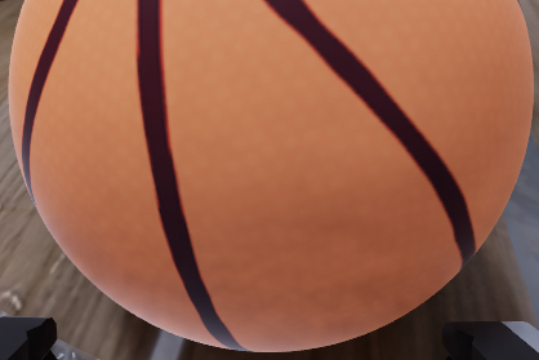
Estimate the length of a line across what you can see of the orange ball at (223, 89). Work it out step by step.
True span ≈ 8.3 cm
Endpoints: (9, 89), (533, 89)
Span in pixels = 533 − 9 = 524 px
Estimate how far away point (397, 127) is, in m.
0.05
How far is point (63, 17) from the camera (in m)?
0.06
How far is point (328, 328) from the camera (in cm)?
6.7
